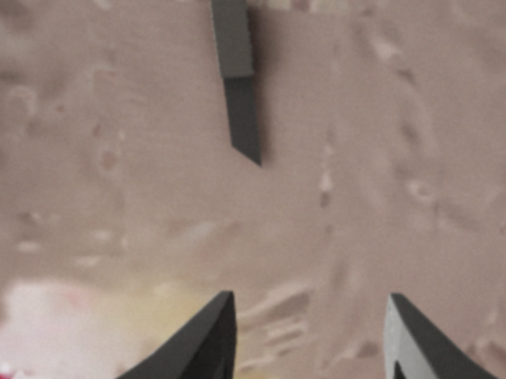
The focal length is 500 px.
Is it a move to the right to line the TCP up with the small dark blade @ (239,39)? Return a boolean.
False
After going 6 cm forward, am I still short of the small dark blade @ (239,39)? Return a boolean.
True
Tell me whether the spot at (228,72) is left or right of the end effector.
Left
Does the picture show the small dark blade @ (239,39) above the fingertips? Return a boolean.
True
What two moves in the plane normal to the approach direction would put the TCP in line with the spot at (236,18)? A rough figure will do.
3 cm left, 4 cm up
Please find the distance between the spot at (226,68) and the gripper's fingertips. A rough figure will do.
13 cm
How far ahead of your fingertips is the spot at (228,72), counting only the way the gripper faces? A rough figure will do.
12 cm
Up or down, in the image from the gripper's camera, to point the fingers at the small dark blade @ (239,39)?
Up
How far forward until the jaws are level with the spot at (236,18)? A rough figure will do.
12 cm
